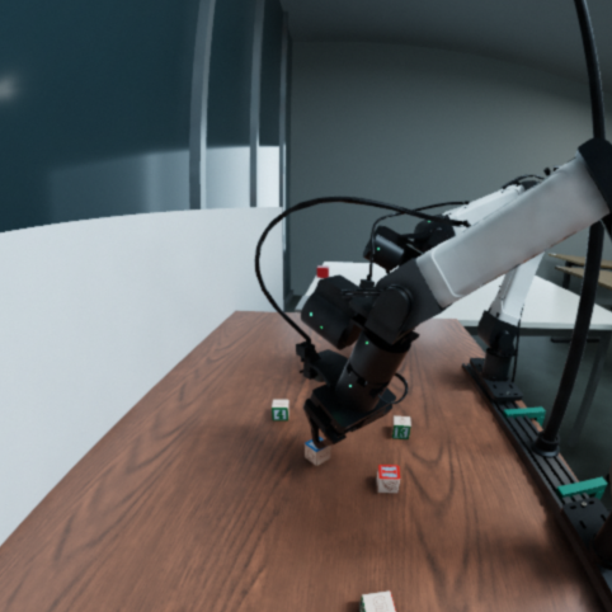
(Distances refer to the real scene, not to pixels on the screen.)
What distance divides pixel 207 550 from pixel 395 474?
276 mm

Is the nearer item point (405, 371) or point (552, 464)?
point (552, 464)

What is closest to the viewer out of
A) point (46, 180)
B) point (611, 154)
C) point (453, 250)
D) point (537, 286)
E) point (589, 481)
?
point (611, 154)

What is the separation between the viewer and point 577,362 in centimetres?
41.4

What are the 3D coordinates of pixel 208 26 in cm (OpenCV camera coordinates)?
(-42.4, -117.7, 112.6)

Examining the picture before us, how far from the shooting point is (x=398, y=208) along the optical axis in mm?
335

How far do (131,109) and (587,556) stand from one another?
1345 millimetres

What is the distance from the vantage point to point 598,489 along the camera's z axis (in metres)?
0.348

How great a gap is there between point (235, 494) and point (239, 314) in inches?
34.67

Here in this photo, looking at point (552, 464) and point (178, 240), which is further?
point (178, 240)

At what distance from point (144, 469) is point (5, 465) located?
226 millimetres

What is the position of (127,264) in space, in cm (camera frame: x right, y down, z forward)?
(-35.7, -8.2, 64.3)

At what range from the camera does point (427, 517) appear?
1.304 ft

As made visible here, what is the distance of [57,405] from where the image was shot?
17.57 inches

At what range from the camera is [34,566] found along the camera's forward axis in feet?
0.866

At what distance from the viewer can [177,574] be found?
0.310m

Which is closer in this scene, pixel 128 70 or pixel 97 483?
pixel 97 483

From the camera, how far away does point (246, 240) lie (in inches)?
56.24

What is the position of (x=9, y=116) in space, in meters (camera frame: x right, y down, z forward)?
(-0.553, -0.350, 0.424)

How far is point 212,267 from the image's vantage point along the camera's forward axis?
108.8cm

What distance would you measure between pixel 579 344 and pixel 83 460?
0.816m

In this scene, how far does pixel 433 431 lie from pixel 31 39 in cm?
110.3

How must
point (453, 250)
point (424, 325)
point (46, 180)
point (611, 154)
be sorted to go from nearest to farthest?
1. point (611, 154)
2. point (453, 250)
3. point (46, 180)
4. point (424, 325)
